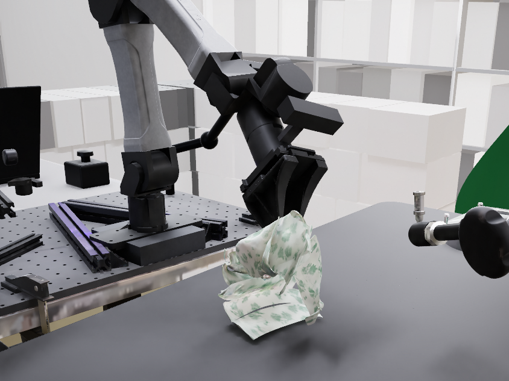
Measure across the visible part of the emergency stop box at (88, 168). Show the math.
True span ≈ 10.8 cm
Edge pixels: (64, 171), (108, 166)
Span in the image = √((108 - 64)² + (171 - 166)²) = 44 px
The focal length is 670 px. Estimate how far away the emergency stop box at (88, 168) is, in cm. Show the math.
Depth = focal length · true span / span in the image = 670 · 10.8 / 44 = 164.5 cm
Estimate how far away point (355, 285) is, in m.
1.097
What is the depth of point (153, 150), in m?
1.137
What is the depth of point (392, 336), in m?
0.927
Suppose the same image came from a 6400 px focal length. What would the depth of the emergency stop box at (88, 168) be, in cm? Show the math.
Depth = focal length · true span / span in the image = 6400 · 10.8 / 44 = 1570.9 cm
